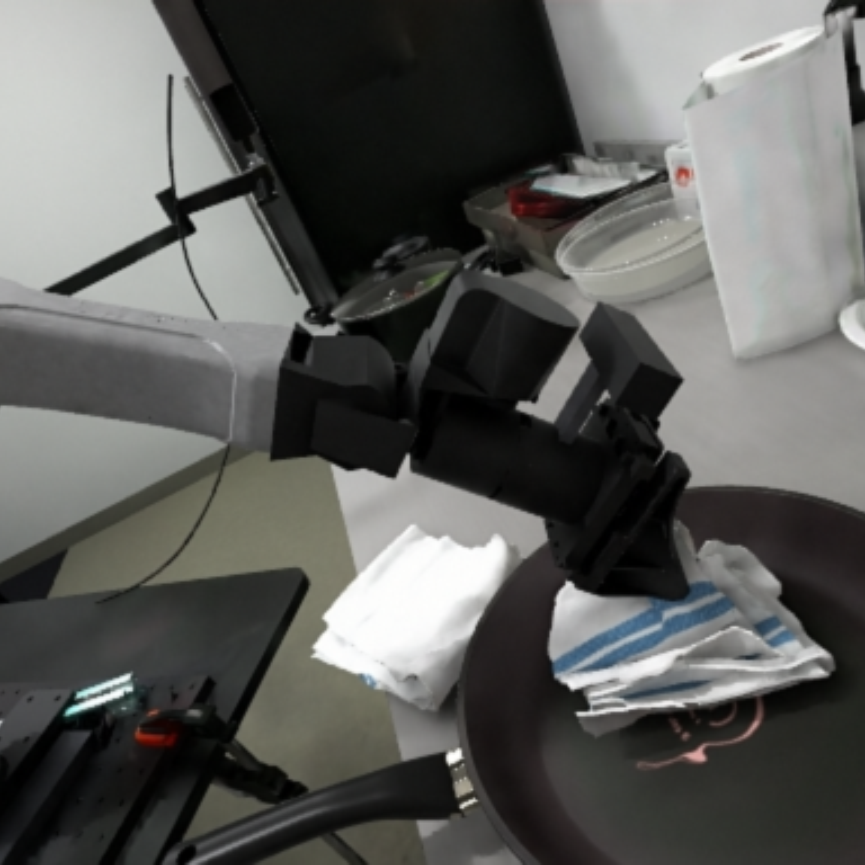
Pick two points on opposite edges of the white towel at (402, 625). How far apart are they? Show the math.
True size ≈ 15.5 cm
Edges: (369, 686), (450, 540)
Size in the image = √((450 − 369)² + (686 − 540)²) = 167 px
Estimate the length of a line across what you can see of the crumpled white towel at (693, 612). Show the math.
True size ≈ 16.6 cm
Edges: (549, 651), (781, 590)
Size in the image = √((781 − 549)² + (651 − 590)²) = 240 px
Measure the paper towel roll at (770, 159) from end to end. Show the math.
True size ≈ 31.9 cm
Edges: (759, 43), (790, 346)
Size in the image = √((790 − 759)² + (346 − 43)²) = 305 px
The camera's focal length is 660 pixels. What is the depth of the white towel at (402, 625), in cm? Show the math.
Distance from the camera = focal length × true size / size in the image = 660 × 15.5 / 167 = 61.3 cm
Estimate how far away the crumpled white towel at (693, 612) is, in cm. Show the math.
Distance from the camera = focal length × true size / size in the image = 660 × 16.6 / 240 = 45.7 cm
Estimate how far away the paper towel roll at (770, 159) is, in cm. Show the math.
Distance from the camera = focal length × true size / size in the image = 660 × 31.9 / 305 = 69.0 cm
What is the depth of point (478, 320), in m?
0.342
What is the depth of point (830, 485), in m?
0.547
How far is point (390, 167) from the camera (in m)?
1.474
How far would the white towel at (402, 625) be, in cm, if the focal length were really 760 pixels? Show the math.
Distance from the camera = focal length × true size / size in the image = 760 × 15.5 / 167 = 70.5 cm
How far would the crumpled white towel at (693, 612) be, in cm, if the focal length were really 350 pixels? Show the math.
Distance from the camera = focal length × true size / size in the image = 350 × 16.6 / 240 = 24.2 cm
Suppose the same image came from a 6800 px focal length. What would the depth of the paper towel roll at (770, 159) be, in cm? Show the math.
Distance from the camera = focal length × true size / size in the image = 6800 × 31.9 / 305 = 711.2 cm
